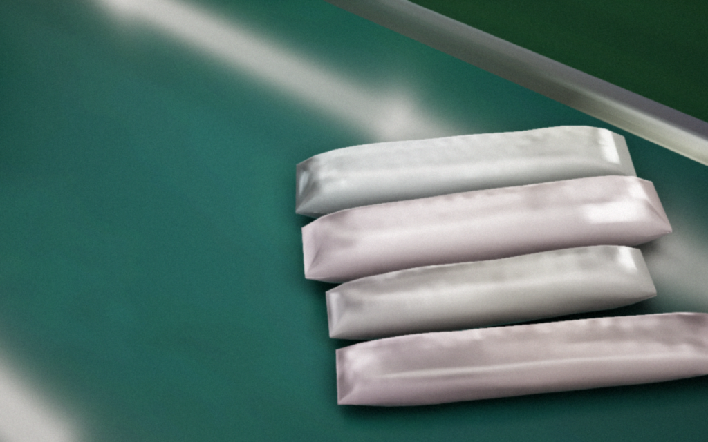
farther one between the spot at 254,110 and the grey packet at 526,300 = the spot at 254,110
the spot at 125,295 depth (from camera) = 28.4 cm
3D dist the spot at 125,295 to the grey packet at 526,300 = 11.7 cm
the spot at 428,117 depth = 32.3 cm
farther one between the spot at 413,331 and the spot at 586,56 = the spot at 586,56
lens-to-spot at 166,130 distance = 33.1 cm
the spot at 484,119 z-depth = 32.0 cm
